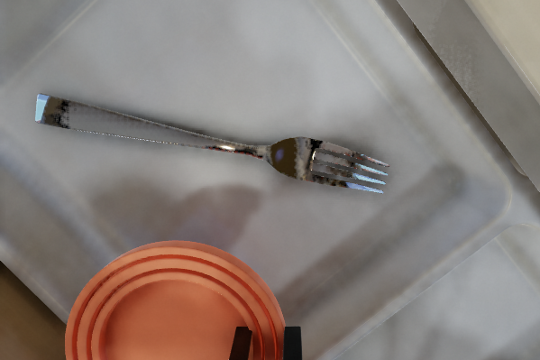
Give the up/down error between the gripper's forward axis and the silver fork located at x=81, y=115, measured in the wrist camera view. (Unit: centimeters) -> 9.8 cm up
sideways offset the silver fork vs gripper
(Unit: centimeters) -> 10.9 cm to the left
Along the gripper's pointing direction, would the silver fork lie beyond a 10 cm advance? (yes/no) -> no
